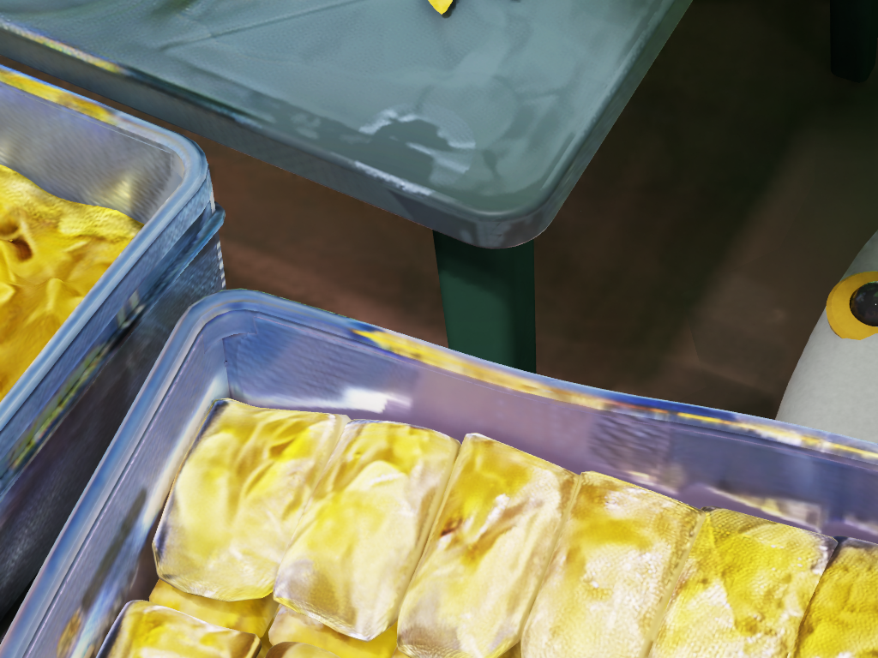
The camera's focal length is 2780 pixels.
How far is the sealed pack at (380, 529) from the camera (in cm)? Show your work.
True size ~ 7.9 cm
Edge pixels: (308, 502), (425, 546)
Size in the image = sqrt((425 - 308)**2 + (546 - 502)**2) = 125 px
Depth = focal length * true size / size in the image = 2780 * 7.9 / 125 = 175.7 cm
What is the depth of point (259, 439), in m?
1.74
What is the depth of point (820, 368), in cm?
219.5
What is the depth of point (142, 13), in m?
1.92
